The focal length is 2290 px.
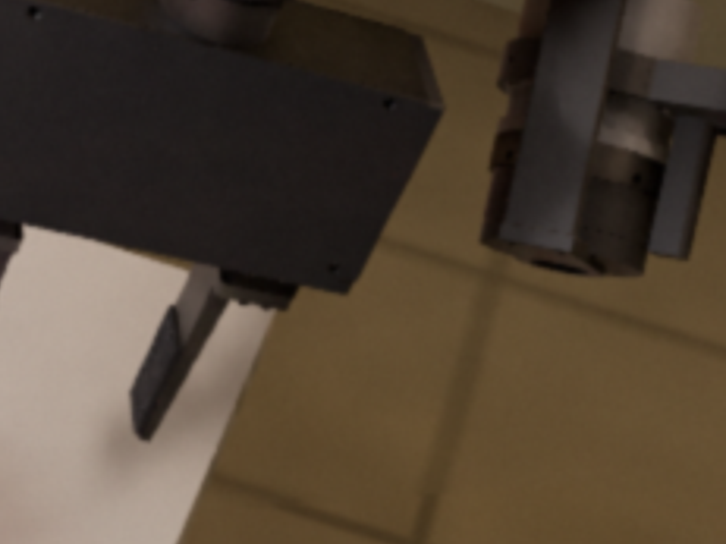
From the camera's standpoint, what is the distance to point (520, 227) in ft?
2.749

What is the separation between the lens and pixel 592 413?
2.245m

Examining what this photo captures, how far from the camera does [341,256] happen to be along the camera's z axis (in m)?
0.774

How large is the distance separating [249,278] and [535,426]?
4.783ft

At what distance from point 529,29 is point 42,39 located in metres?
0.239

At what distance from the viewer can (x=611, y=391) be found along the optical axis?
7.467 ft

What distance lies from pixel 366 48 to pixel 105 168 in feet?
0.308

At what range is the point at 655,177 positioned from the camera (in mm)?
865

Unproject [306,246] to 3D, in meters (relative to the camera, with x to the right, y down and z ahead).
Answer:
(-0.019, -0.008, 0.769)

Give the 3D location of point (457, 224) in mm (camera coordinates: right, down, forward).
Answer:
(100, -50, 2421)

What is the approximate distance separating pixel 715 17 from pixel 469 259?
52.5 cm

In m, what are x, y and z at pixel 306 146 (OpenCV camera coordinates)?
(-0.018, -0.041, 0.743)

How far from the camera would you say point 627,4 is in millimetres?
858

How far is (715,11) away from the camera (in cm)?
269.1

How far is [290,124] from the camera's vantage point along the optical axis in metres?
0.736

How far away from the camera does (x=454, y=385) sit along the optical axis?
2.232 meters
